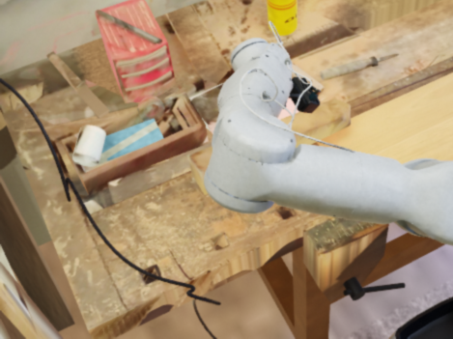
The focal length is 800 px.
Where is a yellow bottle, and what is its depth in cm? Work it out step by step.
Position in the image: (277, 5)
Opposite edges: (266, 3), (297, 2)
Size in the image = √((297 - 266)² + (3 - 2)²) = 31 px
True size ≈ 6.9 cm
Distance from the camera = focal length · true size / size in the image = 800 · 6.9 / 31 = 178.1 cm
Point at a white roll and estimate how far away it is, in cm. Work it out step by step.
Position in the image: (90, 155)
Opposite edges: (84, 166), (94, 125)
Size in the image = √((94 - 84)² + (166 - 125)²) = 42 px
True size ≈ 8.5 cm
Distance from the camera = focal length · true size / size in the image = 800 · 8.5 / 42 = 161.9 cm
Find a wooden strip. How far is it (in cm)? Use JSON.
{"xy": [64, 69], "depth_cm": 178.6}
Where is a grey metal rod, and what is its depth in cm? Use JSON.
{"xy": [149, 36], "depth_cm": 165.4}
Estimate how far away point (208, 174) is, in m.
1.048
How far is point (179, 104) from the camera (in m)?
1.755
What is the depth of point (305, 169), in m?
1.025
